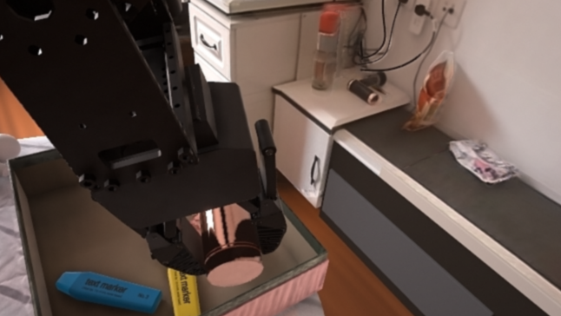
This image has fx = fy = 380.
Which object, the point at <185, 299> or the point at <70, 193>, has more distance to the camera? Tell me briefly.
The point at <70, 193> is farther.
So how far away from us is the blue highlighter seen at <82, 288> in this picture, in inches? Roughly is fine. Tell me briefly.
It's 14 in away.
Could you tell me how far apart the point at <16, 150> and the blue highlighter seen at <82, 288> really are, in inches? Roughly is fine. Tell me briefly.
About 10 in apart.
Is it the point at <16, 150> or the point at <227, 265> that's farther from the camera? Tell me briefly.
Probably the point at <16, 150>.
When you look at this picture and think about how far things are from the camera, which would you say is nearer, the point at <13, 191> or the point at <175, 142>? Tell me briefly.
It looks like the point at <175, 142> is nearer.
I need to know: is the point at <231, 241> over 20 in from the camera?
No.
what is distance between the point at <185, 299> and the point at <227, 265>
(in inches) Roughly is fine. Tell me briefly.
It's about 5 in.
